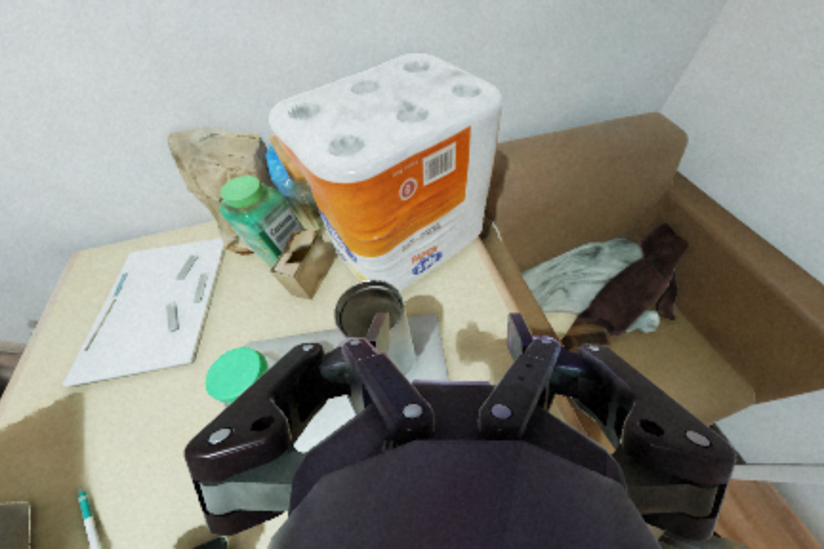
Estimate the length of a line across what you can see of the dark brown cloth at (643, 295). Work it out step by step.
True size ≈ 36.4 cm
Edge pixels: (610, 335), (688, 242)
Apparent size = √((688 - 610)² + (335 - 242)²) = 121 px
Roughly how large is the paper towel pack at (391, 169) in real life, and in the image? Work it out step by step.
True size ≈ 31.4 cm
Edge pixels: (318, 208), (501, 111)
Apparent size = √((501 - 318)² + (208 - 111)²) = 207 px
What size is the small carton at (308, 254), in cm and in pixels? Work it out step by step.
True size ≈ 12.5 cm
Edge pixels: (288, 290), (320, 234)
Apparent size = √((320 - 288)² + (290 - 234)²) = 64 px
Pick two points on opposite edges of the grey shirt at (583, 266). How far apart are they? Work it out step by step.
True size ≈ 14.8 cm
Edge pixels: (574, 248), (597, 293)
Apparent size = √((597 - 574)² + (293 - 248)²) = 51 px
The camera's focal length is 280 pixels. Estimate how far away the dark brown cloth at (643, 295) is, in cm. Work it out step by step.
Depth = focal length × true size / apparent size = 280 × 36.4 / 121 = 84.2 cm
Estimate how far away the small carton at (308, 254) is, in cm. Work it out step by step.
Depth = focal length × true size / apparent size = 280 × 12.5 / 64 = 54.7 cm
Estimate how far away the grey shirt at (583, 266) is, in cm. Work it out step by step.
Depth = focal length × true size / apparent size = 280 × 14.8 / 51 = 81.3 cm
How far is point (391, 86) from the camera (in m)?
0.456
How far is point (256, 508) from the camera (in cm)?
7.4
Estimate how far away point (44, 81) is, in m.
0.434
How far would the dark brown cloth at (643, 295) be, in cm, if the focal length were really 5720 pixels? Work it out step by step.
Depth = focal length × true size / apparent size = 5720 × 36.4 / 121 = 1720.7 cm
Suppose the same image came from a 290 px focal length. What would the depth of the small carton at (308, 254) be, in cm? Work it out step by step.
Depth = focal length × true size / apparent size = 290 × 12.5 / 64 = 56.6 cm
